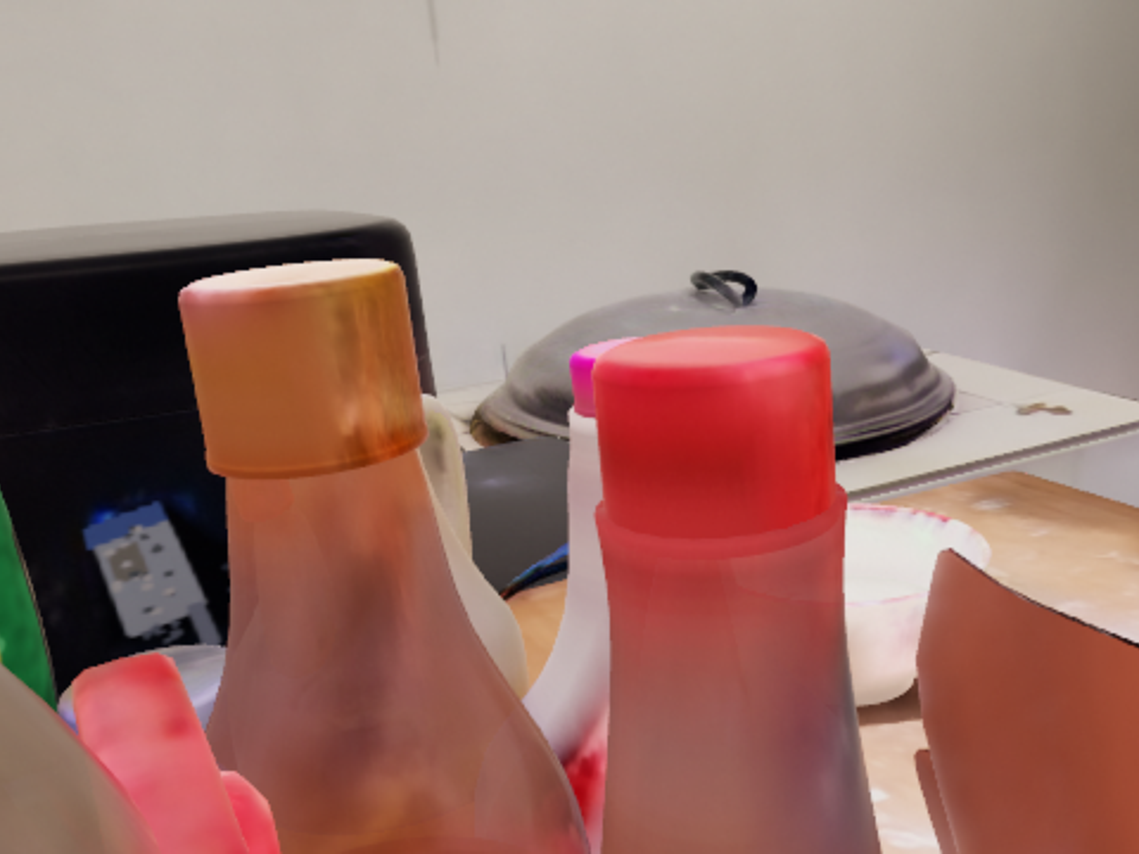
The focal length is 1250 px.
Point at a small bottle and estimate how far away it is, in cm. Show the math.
Pixel: (698, 693)
Opposite edges: (610, 673), (849, 667)
Size in pixels = √((849 − 610)² + (673 − 667)²) = 239 px
Physical size ≈ 2.8 cm
Distance = focal length × physical size / size in pixels = 1250 × 2.8 / 239 = 14.6 cm
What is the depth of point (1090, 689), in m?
0.107
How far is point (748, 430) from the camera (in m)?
0.132
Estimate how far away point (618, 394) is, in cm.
13.7
